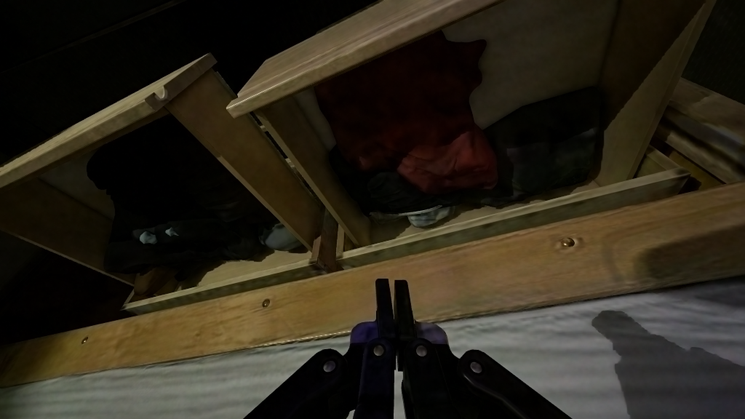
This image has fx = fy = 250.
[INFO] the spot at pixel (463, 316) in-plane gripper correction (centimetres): 11 to the right and 18 down
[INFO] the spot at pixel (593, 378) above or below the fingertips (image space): below
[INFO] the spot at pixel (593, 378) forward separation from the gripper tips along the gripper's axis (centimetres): 6
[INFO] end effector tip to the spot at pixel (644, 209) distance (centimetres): 42
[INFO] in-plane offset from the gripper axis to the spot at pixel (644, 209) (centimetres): 36 to the right and 5 down
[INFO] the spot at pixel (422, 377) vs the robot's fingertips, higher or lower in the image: lower
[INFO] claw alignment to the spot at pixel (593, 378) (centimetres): 23 to the right and 18 down
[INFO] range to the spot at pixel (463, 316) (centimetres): 35
